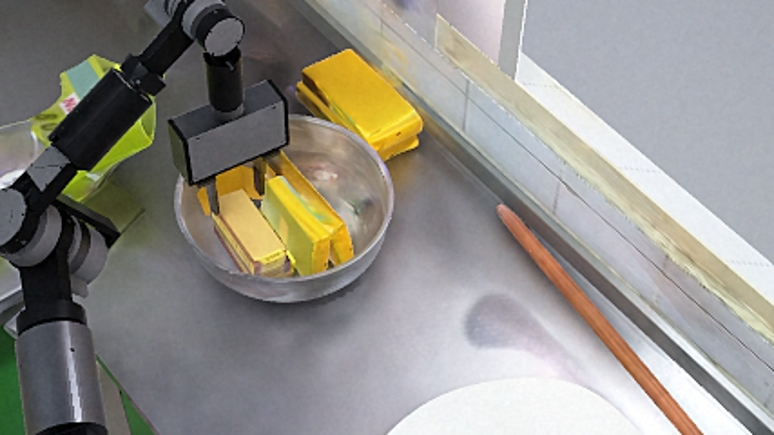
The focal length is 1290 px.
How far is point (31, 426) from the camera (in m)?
1.390
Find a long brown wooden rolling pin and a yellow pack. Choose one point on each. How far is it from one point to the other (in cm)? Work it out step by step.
Long brown wooden rolling pin: pixel (644, 379), depth ≈ 169.4 cm
Yellow pack: pixel (338, 84), depth ≈ 192.2 cm
Offset across the image ≈ 59.7 cm
Depth offset = 192.2 − 169.4 = 22.8 cm
Straight-line distance = √(offset across the image² + depth offset²) = √(59.7² + 22.8²) = 63.9 cm
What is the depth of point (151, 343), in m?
1.694
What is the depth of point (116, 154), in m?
1.770
